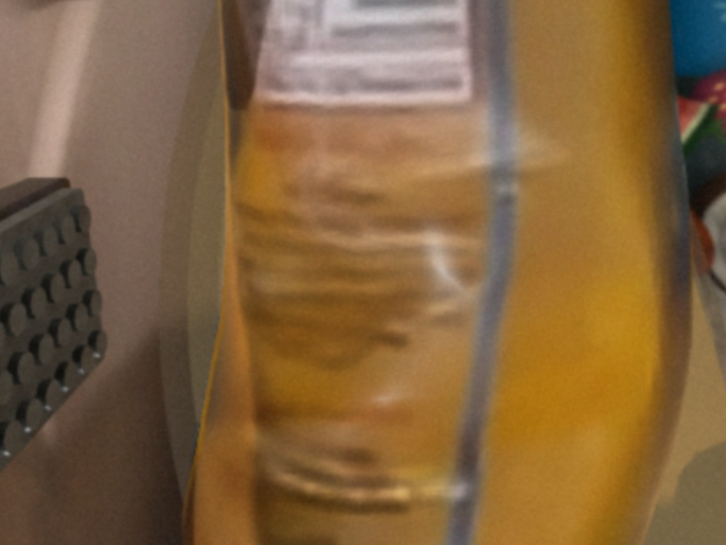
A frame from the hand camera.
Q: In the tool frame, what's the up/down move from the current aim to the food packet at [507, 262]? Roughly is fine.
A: Down: 1 centimetre.
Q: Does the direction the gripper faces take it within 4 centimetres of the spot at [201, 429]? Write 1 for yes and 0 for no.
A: 0
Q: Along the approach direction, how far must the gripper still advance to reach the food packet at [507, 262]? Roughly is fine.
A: About 2 centimetres.
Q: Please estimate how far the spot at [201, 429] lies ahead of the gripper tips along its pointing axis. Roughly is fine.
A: About 3 centimetres.
